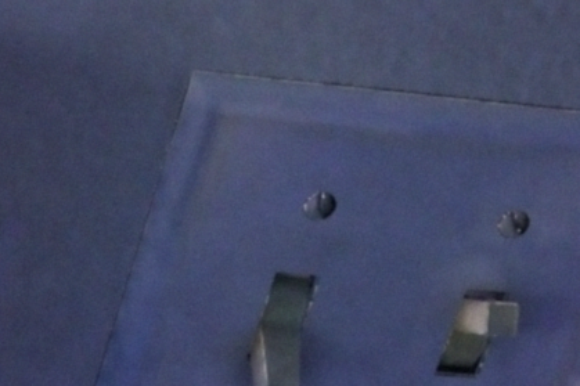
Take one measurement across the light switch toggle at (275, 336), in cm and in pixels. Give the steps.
Actual span: about 1.0 cm
Edges: (254, 334), (300, 339)
Span in the image = sqrt((300 - 254)^2 + (339 - 334)^2) = 46 px
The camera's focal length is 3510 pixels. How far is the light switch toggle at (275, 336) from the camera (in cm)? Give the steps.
Depth = focal length * actual span / span in the image = 3510 * 1.0 / 46 = 76.3 cm
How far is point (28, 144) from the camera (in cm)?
72.8
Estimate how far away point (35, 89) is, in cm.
72.0
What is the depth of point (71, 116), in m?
0.726
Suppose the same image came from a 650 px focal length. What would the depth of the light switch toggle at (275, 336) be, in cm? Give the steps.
Depth = focal length * actual span / span in the image = 650 * 1.0 / 46 = 14.1 cm
